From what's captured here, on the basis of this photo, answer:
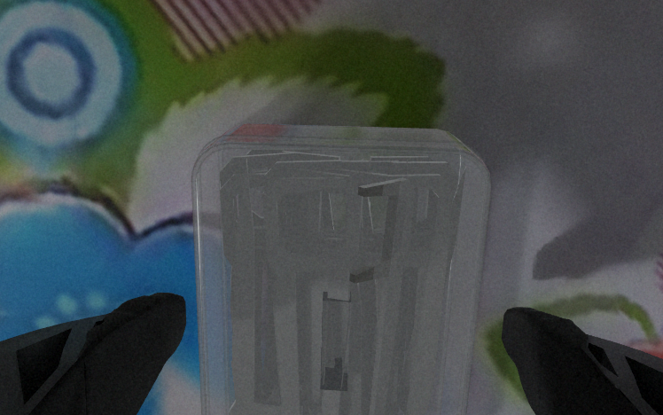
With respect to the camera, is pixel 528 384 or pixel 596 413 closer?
pixel 596 413

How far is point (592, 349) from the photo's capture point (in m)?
0.10

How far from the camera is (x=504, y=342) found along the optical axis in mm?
120

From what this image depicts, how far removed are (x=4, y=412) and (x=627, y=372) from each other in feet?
0.28

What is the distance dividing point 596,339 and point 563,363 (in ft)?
0.04

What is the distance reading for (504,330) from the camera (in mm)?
120

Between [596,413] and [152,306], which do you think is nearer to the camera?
[596,413]

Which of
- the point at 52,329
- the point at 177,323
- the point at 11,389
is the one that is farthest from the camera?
the point at 177,323

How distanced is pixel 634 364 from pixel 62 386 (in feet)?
0.28

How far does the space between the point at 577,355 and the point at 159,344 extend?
0.07 m

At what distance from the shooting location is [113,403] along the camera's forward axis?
91 millimetres

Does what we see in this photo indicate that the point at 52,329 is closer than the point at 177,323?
Yes

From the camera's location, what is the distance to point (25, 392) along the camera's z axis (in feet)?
0.28

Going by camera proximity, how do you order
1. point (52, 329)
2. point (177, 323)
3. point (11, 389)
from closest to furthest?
point (11, 389) < point (52, 329) < point (177, 323)

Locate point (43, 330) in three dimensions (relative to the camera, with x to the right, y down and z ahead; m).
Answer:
(-0.048, 0.021, 0.092)

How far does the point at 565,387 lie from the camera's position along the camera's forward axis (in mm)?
93

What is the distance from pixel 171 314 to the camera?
0.369 feet

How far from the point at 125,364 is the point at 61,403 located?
0.02 meters

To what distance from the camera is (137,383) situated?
10.0 centimetres

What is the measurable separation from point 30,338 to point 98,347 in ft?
0.04

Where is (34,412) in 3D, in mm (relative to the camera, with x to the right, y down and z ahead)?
(-37, 25, 68)

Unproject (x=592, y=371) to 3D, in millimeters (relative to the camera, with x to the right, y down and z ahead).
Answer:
(39, 25, 84)

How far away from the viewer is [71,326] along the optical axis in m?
0.10
